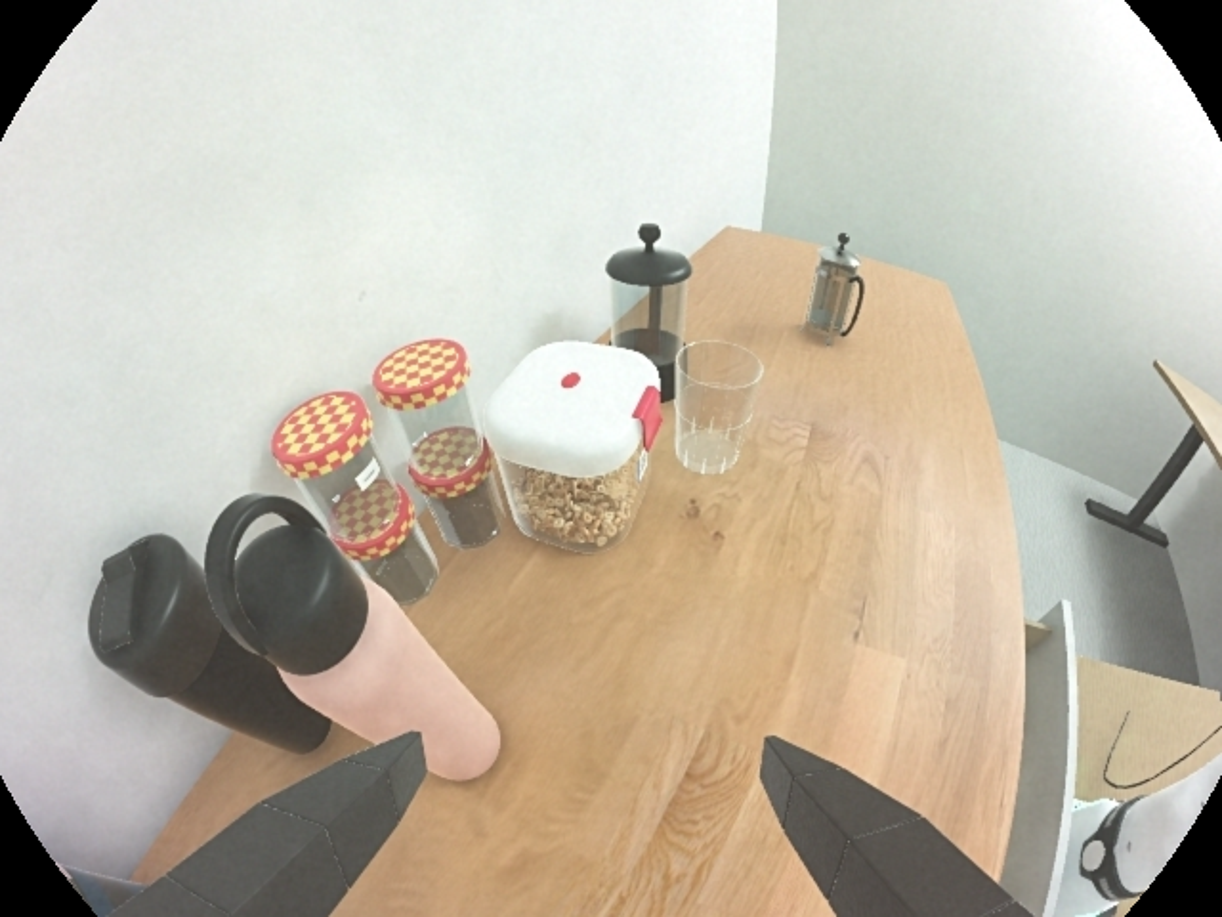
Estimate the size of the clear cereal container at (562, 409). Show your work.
Real span ≈ 19.2 cm
Opposite edges: (545, 542), (588, 344)
Apparent span = √((588 − 545)² + (542 − 344)²) = 203 px
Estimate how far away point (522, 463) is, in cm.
37.1
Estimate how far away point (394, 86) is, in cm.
26.5
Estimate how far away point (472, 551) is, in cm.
45.0
